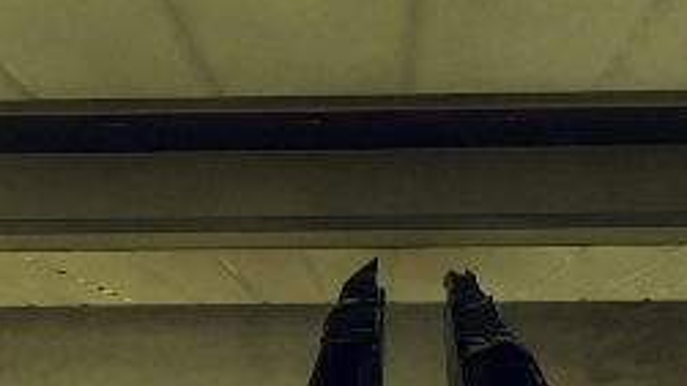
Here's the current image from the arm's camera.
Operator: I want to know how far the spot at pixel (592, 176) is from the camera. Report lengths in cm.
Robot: 8.3cm
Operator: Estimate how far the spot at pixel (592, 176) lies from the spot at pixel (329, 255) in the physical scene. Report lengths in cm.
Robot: 8.6cm
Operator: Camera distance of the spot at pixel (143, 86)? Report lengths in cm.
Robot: 7.6cm
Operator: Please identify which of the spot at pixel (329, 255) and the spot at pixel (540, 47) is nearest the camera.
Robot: the spot at pixel (540, 47)
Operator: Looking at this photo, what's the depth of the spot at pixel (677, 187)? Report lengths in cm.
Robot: 8.1cm
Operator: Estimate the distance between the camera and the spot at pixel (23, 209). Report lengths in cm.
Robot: 8.9cm
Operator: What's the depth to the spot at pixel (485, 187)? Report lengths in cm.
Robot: 8.4cm
